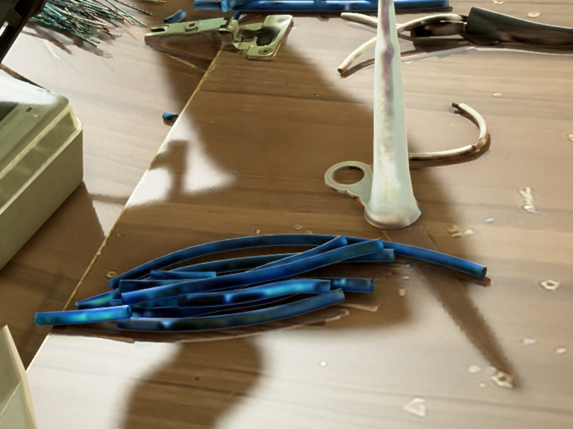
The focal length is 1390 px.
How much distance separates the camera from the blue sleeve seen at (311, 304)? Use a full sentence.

The blue sleeve seen at (311, 304) lies at roughly 22 inches from the camera.

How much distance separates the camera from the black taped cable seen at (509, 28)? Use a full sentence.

The black taped cable seen at (509, 28) lies at roughly 28 inches from the camera.

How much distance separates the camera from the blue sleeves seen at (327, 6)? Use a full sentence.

The blue sleeves seen at (327, 6) lies at roughly 30 inches from the camera.

